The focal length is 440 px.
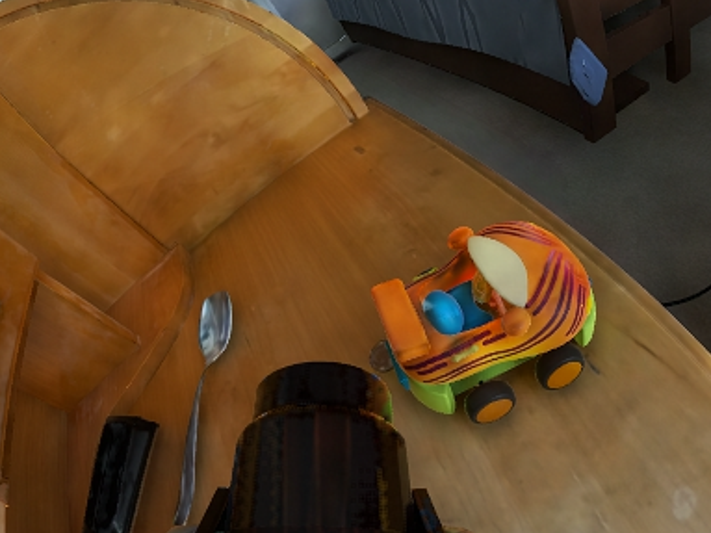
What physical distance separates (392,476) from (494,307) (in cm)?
12.5

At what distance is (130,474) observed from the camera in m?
0.293

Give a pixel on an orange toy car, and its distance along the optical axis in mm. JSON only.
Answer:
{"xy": [502, 294], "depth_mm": 196}

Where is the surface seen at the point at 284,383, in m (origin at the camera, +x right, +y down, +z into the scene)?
(-0.027, 0.045, 0.162)

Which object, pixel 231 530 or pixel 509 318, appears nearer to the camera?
pixel 231 530

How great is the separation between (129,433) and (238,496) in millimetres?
240

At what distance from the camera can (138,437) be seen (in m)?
0.314

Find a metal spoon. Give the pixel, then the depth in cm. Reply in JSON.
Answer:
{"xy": [216, 314], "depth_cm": 37.9}

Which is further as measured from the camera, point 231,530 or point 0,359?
point 0,359

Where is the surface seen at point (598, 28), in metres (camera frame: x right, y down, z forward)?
(0.688, -0.699, 0.991)

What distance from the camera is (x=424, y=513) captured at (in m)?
0.138

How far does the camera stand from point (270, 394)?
16.2cm

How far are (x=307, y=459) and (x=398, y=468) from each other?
3.5cm

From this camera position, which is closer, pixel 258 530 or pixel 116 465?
pixel 258 530

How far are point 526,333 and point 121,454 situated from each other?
318 mm

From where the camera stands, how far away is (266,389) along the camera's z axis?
166mm

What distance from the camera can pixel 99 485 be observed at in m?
0.285

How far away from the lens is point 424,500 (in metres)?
0.147

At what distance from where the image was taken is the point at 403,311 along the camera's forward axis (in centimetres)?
21.9
